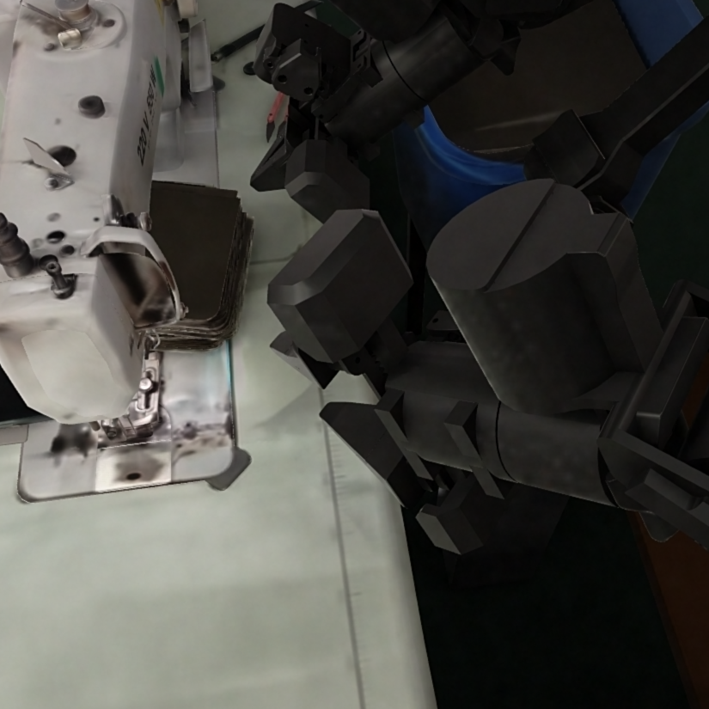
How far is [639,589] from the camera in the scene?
4.491 ft

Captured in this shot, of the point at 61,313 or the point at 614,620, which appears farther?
the point at 614,620

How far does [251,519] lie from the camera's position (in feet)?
2.177

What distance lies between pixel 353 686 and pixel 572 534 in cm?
92.4

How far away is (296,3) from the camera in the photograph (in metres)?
1.056

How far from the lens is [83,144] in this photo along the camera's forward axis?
23.06 inches

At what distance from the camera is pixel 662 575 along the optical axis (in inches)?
37.07

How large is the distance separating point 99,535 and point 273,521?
140 millimetres

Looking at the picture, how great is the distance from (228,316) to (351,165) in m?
0.219

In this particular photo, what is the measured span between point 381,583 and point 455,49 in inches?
15.27

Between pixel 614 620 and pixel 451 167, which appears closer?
pixel 451 167

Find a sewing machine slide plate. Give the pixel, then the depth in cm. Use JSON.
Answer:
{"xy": [131, 463], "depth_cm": 69.4}

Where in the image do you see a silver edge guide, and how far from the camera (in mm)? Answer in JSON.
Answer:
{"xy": [151, 410], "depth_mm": 719}

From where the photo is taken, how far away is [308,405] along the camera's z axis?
723 millimetres

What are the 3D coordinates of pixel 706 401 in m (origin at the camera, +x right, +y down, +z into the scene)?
(0.123, 0.017, 0.285)

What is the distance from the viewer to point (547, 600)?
4.471 ft

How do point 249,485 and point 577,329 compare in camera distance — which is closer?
point 577,329

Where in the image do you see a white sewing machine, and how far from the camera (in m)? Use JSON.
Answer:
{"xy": [68, 331], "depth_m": 0.517}

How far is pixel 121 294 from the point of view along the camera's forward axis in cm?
56.2

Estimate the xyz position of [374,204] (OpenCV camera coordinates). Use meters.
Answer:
(0.045, -0.340, 1.881)
